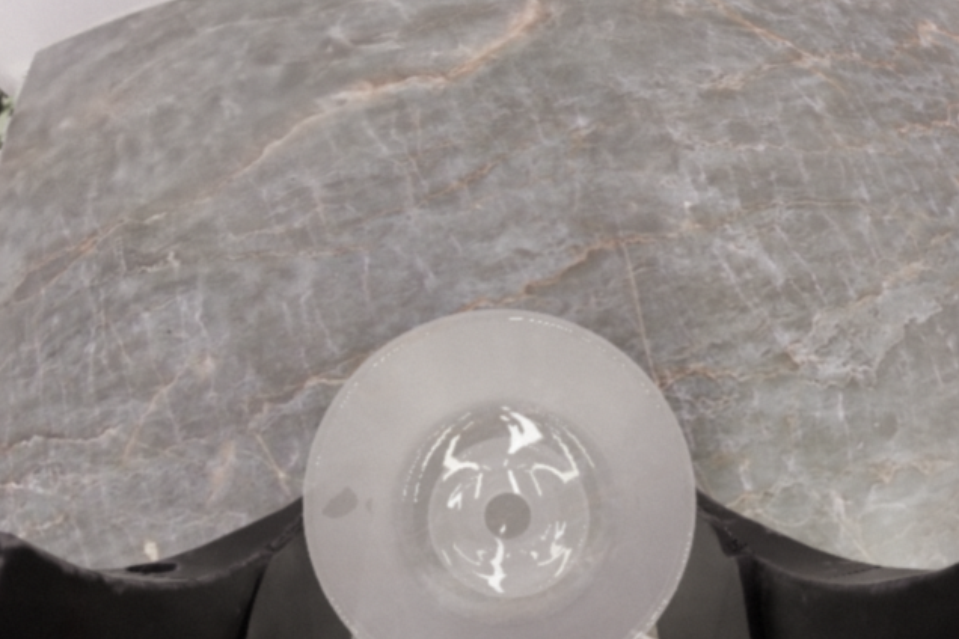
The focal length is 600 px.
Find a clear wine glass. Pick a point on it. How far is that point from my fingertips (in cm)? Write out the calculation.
Where the fingertips would meet: at (502, 460), depth ≈ 14.3 cm
Clear wine glass: at (516, 464), depth ≈ 17.3 cm
Forward = object depth - fingertip depth = 17.3 - 14.3 = 3.0 cm
Right of the fingertips ≈ 0.4 cm
Down from the fingertips ≈ 0.5 cm
Straight-line distance = sqrt(forward^2 + right^2 + down^2) = sqrt(3.0^2 + 0.4^2 + 0.5^2) = 3.1 cm
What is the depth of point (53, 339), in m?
0.238
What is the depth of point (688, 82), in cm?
26.2
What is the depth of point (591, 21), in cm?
26.9
